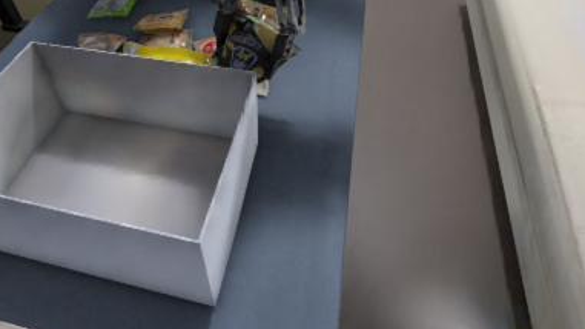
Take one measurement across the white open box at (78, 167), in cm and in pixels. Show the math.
Actual size ≈ 24.3 cm
Edges: (54, 264), (109, 52)
Apparent size = sqrt((109 - 54)^2 + (264 - 52)^2) = 219 px
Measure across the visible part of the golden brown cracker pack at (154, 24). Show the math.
Actual size ≈ 8.8 cm
Edges: (132, 28), (184, 19)
Apparent size = sqrt((184 - 132)^2 + (28 - 19)^2) = 53 px
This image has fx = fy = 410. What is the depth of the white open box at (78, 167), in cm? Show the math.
Depth = focal length * actual size / apparent size = 410 * 24.3 / 219 = 45.5 cm
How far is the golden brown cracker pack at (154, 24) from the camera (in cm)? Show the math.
Depth = focal length * actual size / apparent size = 410 * 8.8 / 53 = 68.1 cm
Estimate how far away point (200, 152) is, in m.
0.530
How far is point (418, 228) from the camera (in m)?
1.063
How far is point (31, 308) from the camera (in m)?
0.415
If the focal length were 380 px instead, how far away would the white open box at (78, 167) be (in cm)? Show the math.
Depth = focal length * actual size / apparent size = 380 * 24.3 / 219 = 42.2 cm
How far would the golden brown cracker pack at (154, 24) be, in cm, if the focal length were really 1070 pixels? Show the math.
Depth = focal length * actual size / apparent size = 1070 * 8.8 / 53 = 177.7 cm
